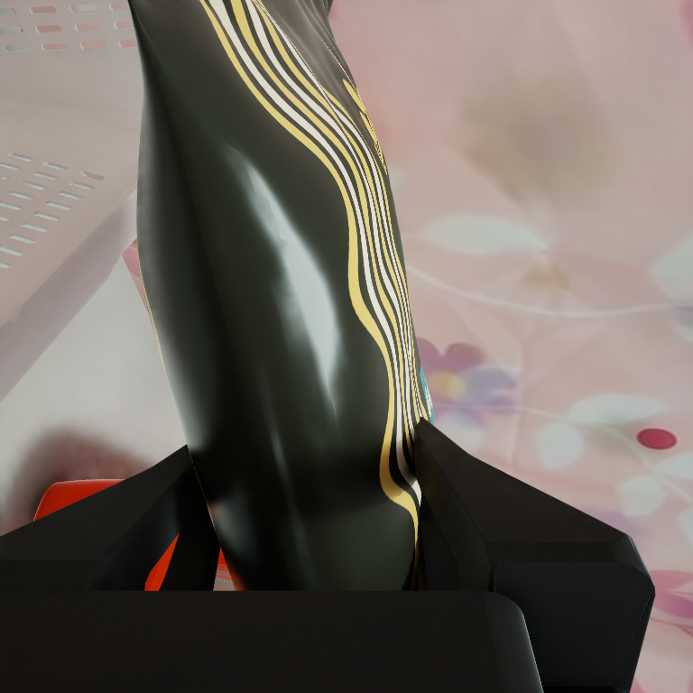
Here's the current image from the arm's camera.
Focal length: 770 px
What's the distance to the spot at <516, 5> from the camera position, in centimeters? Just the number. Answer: 28.7
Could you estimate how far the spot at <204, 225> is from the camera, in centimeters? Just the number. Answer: 10.5
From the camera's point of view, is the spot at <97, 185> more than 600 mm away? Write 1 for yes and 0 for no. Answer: 0
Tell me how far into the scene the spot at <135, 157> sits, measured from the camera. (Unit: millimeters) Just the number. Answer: 302
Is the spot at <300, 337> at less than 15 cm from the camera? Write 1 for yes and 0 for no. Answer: 1
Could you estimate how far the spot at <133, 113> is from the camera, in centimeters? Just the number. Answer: 31.1
